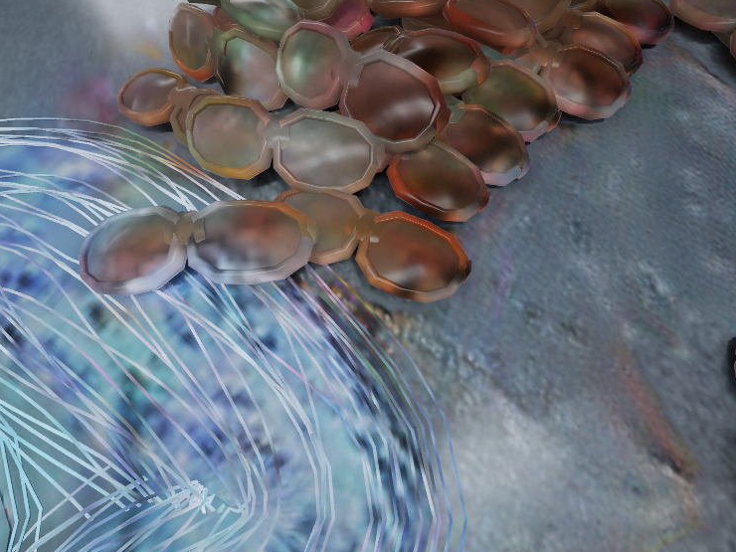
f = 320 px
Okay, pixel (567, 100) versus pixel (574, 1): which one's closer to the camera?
pixel (567, 100)
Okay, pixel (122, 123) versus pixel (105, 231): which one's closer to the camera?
pixel (105, 231)
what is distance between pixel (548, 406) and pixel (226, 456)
about 13.4 cm
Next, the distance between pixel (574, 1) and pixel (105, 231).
about 32.0 cm
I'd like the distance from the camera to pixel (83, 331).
about 13.5 cm
